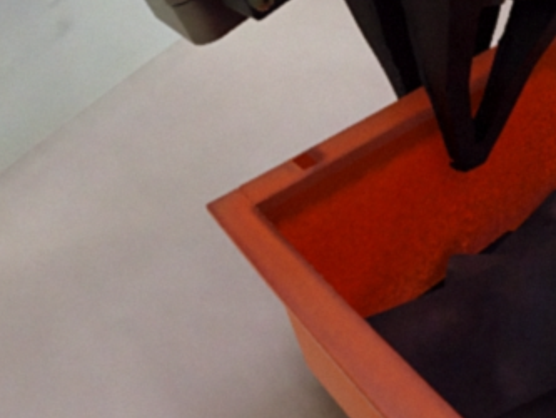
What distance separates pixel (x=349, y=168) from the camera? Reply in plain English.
The distance from the camera to pixel (x=349, y=168) is 7.1 inches.
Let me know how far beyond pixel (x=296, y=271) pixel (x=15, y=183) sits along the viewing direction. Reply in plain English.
The distance from the camera to pixel (x=15, y=183) minus the distance to pixel (x=296, y=271) comes out to 10.2 inches.
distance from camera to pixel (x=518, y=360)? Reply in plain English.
Pixel (x=518, y=360) lies at roughly 7.1 inches from the camera.
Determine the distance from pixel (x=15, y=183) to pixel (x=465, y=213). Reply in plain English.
Pixel (x=15, y=183) and pixel (x=465, y=213) are 12.2 inches apart.
